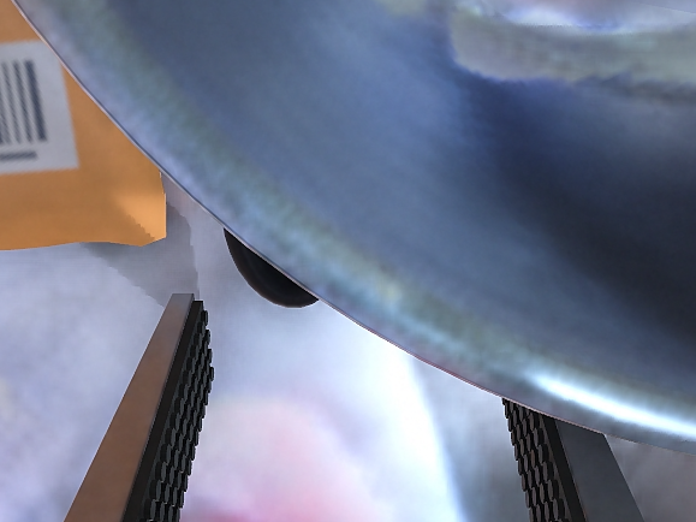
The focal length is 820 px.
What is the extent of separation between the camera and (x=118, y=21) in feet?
0.299

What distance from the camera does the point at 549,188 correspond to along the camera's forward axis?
15.1 cm

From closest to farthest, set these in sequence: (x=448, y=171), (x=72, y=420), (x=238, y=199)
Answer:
1. (x=238, y=199)
2. (x=448, y=171)
3. (x=72, y=420)

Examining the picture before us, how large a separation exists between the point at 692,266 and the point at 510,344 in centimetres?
5.6

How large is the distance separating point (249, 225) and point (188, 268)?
3.72 inches

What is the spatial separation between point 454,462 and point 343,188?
0.116 m

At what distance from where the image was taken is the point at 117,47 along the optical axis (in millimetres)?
91

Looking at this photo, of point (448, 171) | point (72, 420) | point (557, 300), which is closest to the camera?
point (557, 300)

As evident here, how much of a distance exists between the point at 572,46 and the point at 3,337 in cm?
14.5

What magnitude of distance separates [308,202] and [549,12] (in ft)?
0.304

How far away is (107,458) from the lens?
129 millimetres

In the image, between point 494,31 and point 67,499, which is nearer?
point 494,31

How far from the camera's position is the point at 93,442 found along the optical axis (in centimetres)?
20.5

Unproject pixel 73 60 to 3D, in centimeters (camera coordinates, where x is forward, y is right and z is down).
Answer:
(9.2, -3.1, -2.2)

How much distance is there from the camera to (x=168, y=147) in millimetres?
95

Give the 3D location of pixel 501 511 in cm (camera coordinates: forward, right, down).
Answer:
(21.2, 4.0, 6.5)

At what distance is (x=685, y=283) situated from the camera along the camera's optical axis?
0.137 meters

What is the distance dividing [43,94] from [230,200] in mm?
81

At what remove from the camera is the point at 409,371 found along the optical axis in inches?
7.79

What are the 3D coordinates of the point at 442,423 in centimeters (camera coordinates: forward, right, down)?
(20.3, 2.3, 4.0)

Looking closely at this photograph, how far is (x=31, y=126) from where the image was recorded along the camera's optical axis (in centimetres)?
16.1

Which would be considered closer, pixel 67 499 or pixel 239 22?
pixel 239 22

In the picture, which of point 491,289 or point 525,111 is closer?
point 491,289
